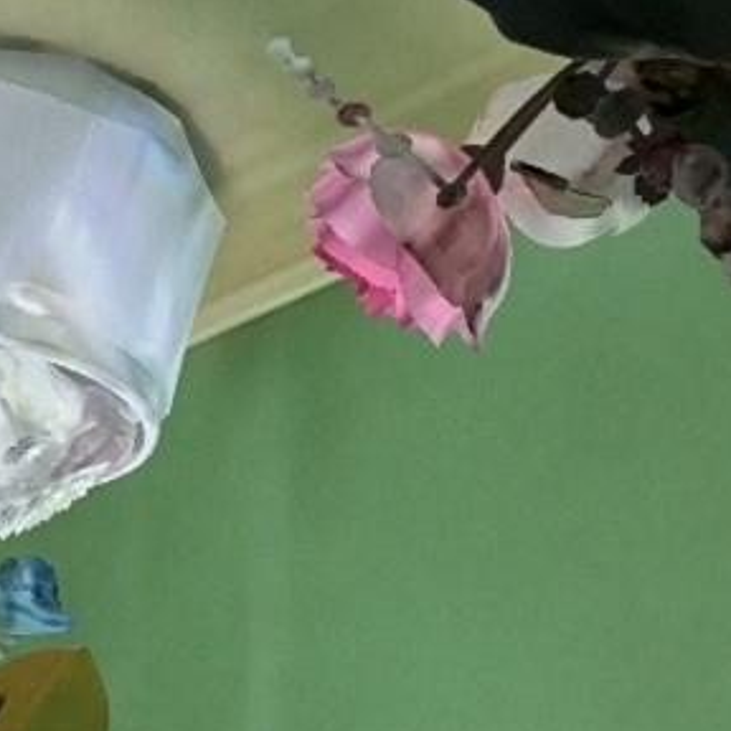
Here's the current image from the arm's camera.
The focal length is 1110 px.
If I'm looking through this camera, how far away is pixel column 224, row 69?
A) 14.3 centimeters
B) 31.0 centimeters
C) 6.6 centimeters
B
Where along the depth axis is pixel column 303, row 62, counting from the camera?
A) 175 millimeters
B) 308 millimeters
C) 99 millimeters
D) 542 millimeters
A
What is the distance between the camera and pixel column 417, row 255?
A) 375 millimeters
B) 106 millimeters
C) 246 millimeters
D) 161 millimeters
D
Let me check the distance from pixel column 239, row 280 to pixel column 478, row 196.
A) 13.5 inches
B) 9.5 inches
B
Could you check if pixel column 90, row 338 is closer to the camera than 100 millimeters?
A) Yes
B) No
B
